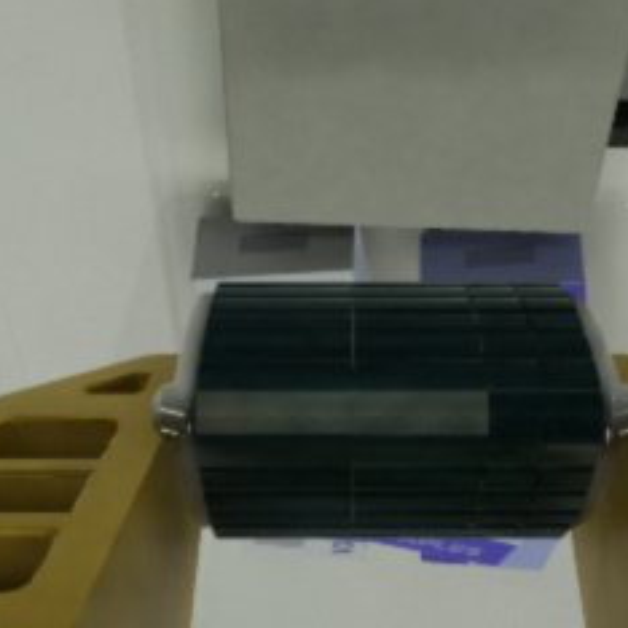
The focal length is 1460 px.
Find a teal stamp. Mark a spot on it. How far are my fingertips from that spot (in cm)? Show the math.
Where the fingertips would meet: at (386, 399), depth ≈ 15.0 cm
Teal stamp: at (382, 385), depth ≈ 11.9 cm
Ahead = object depth - fingertip depth = 11.9 - 15.0 = -3.1 cm
Right of the fingertips ≈ -0.1 cm
Down from the fingertips ≈ -0.4 cm
Total distance = √(ahead² + right² + down²) = √((-3.1)² + (-0.1)² + (-0.4)²) = 3.1 cm
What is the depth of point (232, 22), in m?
0.204
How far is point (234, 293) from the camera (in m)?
0.136
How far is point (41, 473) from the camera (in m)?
0.113
